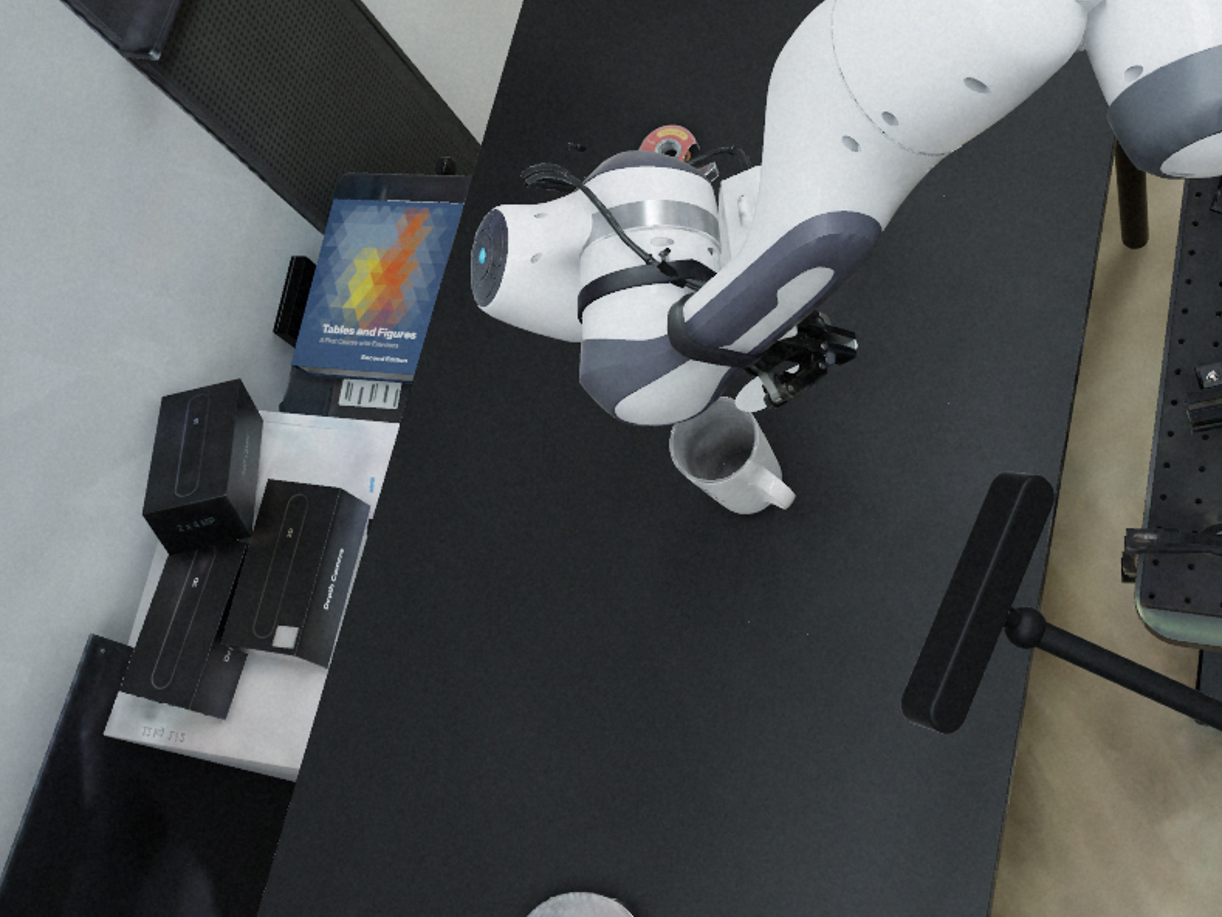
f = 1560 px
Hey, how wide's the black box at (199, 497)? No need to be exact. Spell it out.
Twelve centimetres

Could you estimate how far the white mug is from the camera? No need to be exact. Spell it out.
One hundred fifty-five centimetres

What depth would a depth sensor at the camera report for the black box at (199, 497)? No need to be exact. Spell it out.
One hundred seventy-eight centimetres

